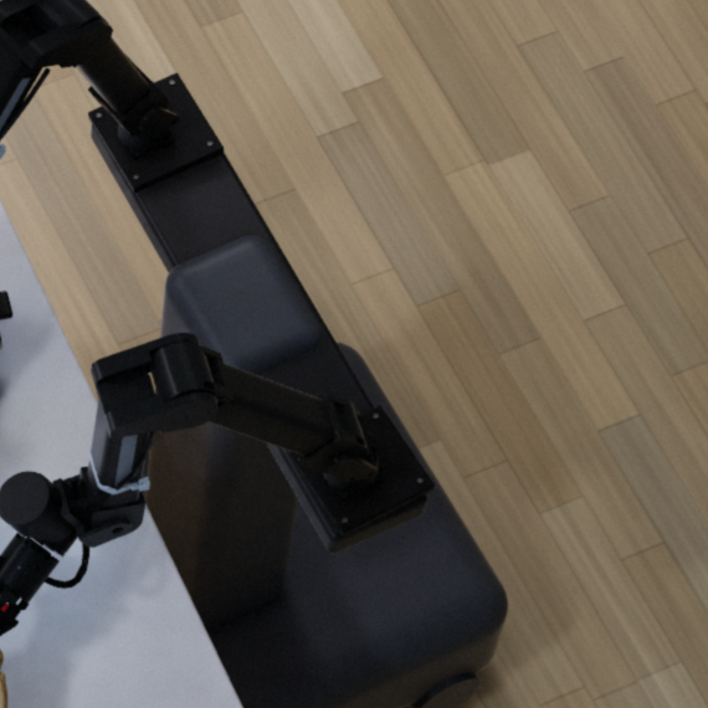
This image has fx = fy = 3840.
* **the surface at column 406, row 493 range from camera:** 14.2 ft.
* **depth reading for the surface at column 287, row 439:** 13.7 ft.
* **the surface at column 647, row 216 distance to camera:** 18.6 ft.
